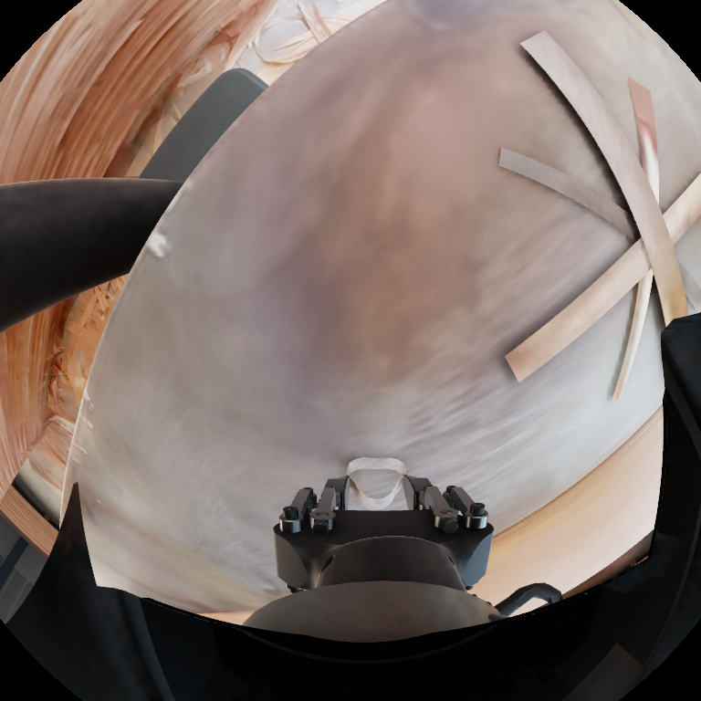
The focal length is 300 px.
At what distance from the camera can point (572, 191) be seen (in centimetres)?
13.4

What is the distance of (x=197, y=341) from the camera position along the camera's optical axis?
0.193 m

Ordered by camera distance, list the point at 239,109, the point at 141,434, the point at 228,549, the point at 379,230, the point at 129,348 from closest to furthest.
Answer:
the point at 379,230 → the point at 129,348 → the point at 141,434 → the point at 228,549 → the point at 239,109

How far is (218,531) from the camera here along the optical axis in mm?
306

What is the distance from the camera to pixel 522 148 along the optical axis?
5.09 inches

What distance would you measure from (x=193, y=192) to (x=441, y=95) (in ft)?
0.516

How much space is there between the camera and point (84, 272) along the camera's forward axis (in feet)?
0.676

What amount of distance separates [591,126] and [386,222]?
0.507 feet

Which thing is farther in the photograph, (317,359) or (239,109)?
(239,109)

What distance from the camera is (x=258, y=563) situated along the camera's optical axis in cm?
33.9

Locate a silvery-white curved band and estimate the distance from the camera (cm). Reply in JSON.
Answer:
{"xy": [380, 464], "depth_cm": 23.1}

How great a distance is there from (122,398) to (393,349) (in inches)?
9.62

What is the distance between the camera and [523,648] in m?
0.009

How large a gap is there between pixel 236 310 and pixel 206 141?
0.626 meters

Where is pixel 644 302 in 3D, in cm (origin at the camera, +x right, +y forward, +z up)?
(23.0, 15.6, 3.7)

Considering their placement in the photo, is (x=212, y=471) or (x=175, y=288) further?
(x=212, y=471)

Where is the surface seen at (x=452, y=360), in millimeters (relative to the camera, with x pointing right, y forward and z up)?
(66, 190, -7)

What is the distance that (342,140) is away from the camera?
0.137 m
